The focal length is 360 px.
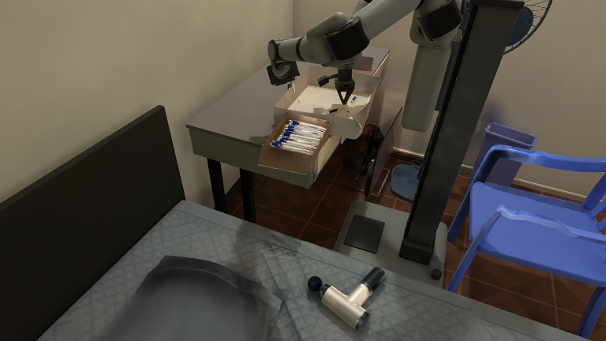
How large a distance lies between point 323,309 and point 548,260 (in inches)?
33.37

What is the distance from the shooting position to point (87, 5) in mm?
967

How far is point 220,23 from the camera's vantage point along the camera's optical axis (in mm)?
1560

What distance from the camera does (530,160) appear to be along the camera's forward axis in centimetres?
148.1

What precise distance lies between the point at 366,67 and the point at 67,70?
1318 mm

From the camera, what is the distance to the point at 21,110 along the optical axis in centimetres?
87.5

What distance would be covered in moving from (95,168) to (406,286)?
0.997 metres

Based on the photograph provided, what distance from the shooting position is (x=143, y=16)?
115.4 centimetres

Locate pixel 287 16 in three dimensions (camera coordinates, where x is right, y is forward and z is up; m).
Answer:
(-0.094, 2.200, 0.938)

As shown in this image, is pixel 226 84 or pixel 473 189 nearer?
pixel 473 189

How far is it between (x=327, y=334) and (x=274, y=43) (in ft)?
2.705

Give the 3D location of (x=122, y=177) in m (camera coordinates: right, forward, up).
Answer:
(-0.569, 1.136, -0.024)

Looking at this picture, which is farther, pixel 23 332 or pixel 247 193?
pixel 247 193

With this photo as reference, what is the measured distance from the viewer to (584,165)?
1414 millimetres

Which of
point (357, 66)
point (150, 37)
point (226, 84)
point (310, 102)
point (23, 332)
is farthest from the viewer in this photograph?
point (357, 66)

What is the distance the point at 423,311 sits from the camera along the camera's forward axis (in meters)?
1.066

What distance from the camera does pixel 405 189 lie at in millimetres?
2136

